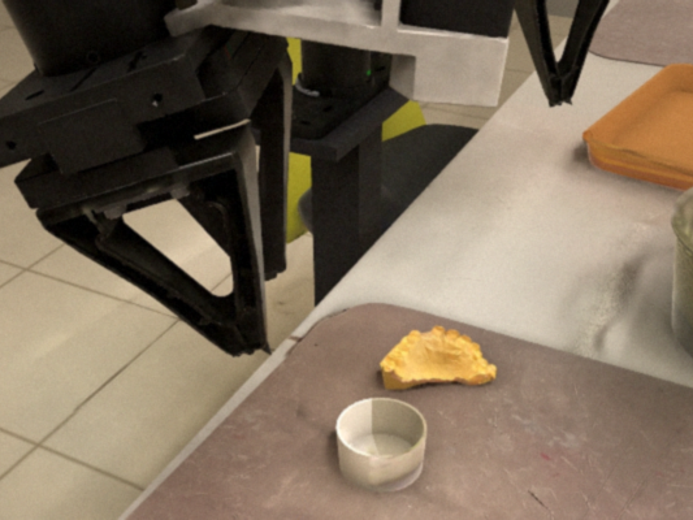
Prompt: Estimate the camera's range to the point at 585,42. (Unit: centimetres) Digits only.
Response: 49.5

Prompt: Say the depth of the yellow plaster dental cast @ 438,355. (Unit: centimetres) Digits only.
Response: 56.1

Prompt: Camera distance of the point at 535,307 in centimetres? Digits only.
Response: 62.3

Prompt: Depth to the white cup @ 380,437, please. (Unit: centimetres) Digits only.
Response: 51.2

Prompt: Which of the point at 527,307 or the point at 427,38 is the shorter distance from the camera?
Response: point at 427,38

Prompt: ok so the point at 514,232 and the point at 668,11, which one is further away from the camera in this shot
Response: point at 668,11

Prompt: How far is the point at 484,51 from where the picture was taken in centimetres? Digits only.
Response: 26.1

Prompt: Length of the straight line joining the white cup @ 380,437 and the yellow plaster dental cast @ 438,355 in centimetres? Digits only.
Response: 7.2

